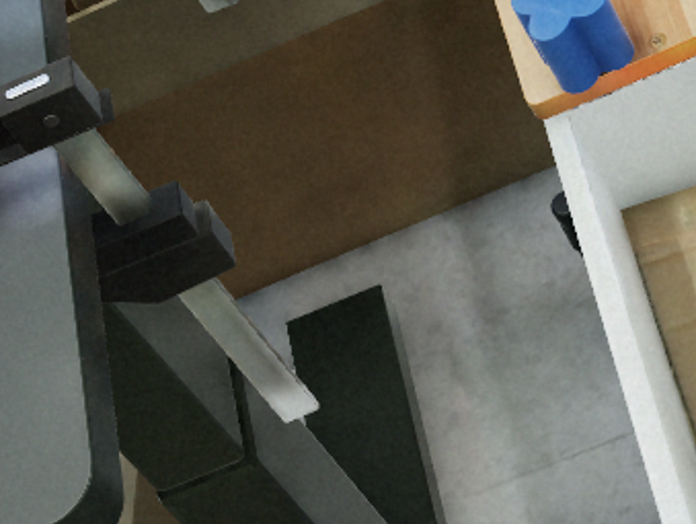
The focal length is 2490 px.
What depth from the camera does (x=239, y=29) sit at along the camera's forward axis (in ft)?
5.256

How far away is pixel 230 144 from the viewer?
1711 millimetres

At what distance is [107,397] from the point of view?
91.8cm

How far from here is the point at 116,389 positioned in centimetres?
123.0

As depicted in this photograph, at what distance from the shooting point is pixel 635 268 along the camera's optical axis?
3.587 ft

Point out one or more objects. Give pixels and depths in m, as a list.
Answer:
- blue block (555,13): 1.035 m

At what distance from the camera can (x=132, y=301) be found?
3.356 feet

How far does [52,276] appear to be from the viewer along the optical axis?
0.935 m

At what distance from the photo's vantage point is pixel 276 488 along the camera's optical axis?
1.321 m

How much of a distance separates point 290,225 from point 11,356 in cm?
87.5

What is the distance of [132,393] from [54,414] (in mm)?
338

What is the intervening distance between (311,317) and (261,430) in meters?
0.442

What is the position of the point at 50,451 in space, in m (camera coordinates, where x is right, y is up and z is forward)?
(-0.106, -0.067, 0.889)

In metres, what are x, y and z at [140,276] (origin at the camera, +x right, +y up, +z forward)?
(-0.084, -0.006, 1.012)
